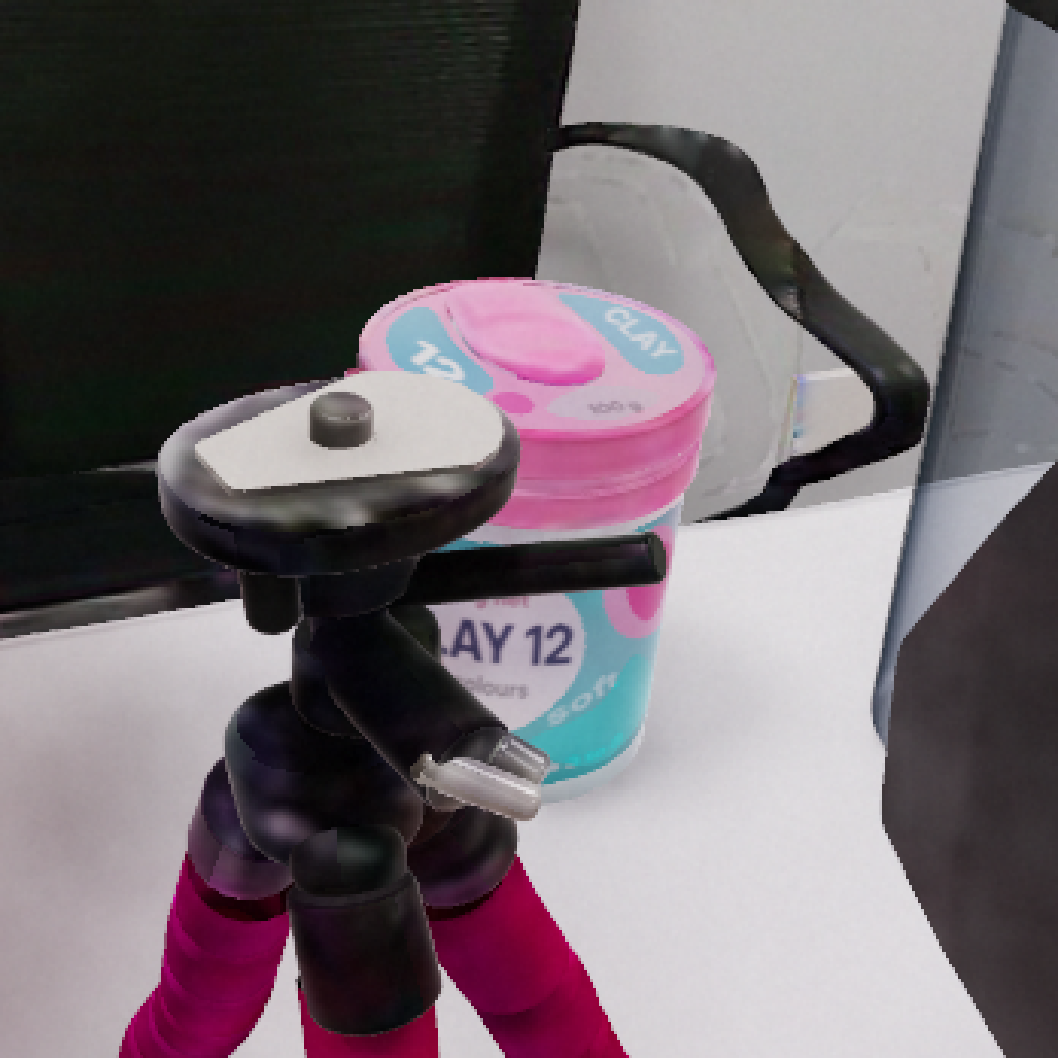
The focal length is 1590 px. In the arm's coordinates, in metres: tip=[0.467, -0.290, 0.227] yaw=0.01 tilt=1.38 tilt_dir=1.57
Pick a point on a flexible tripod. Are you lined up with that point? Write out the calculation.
Flexible tripod: pixel (348, 788)
Where the gripper would land if lowered vertically: below the image
Offset right in the image ≈ 0.005 m
Offset up in the image ≈ 0.051 m
Image right, in the arm's axes = (cos(yaw), sin(yaw)) = (cos(0.01), sin(0.01)) = (1.000, 0.010)
Image up, in the arm's axes = (-sin(yaw), cos(yaw)) = (-0.010, 1.000)
Move = offset right * image right + offset up * image up = 0.005 * (1.000, 0.010) + 0.051 * (-0.010, 1.000) = (0.004, 0.051) m
Target = tip + move = (0.467, -0.290) + (0.004, 0.051) = (0.471, -0.239) m
Distance to move = sqrt(0.004^2 + 0.051^2) = 0.051 m
Lined up (within 0.02 m)? 0.051 >= 0.02, so no
